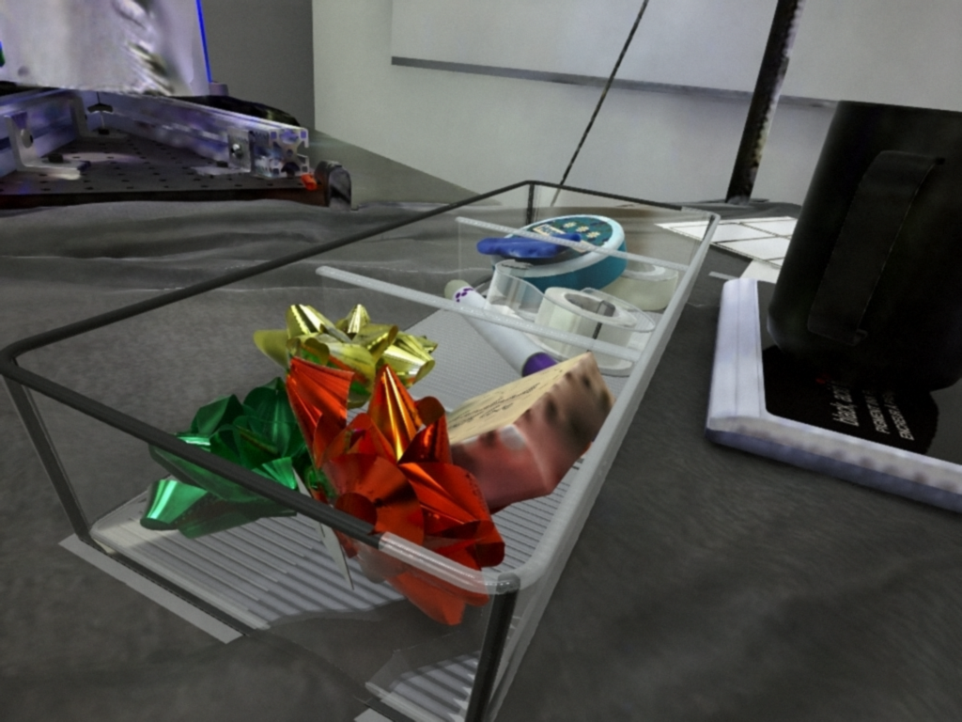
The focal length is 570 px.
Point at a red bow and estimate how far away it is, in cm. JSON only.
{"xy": [396, 497], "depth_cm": 9.2}
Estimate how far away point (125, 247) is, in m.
0.339
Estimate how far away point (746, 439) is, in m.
0.216
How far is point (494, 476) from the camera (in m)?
0.137
